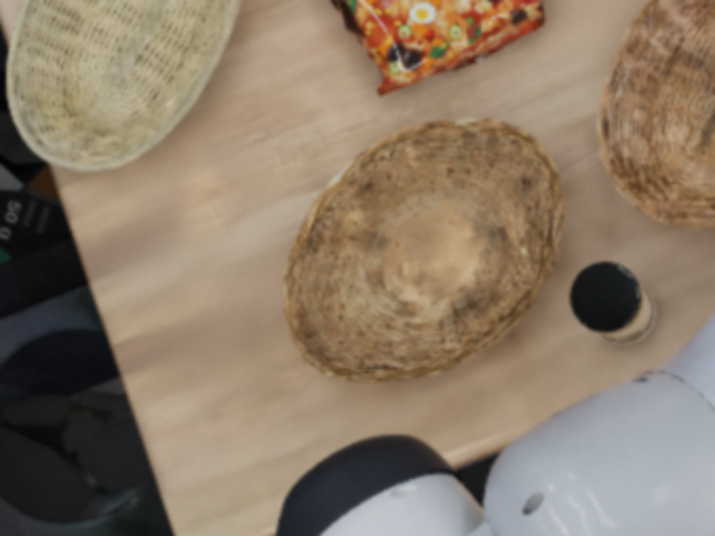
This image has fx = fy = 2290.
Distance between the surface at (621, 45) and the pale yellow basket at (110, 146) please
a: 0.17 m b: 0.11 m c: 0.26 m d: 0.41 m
d
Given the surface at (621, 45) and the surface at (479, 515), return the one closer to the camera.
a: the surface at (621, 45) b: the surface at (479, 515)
b
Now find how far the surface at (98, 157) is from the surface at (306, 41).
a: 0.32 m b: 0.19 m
b
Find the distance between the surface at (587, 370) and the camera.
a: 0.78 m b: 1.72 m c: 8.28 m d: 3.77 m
b
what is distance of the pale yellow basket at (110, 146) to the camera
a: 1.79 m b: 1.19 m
a
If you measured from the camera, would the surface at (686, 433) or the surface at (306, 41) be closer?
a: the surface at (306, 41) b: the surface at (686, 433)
b
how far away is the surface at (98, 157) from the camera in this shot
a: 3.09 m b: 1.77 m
b
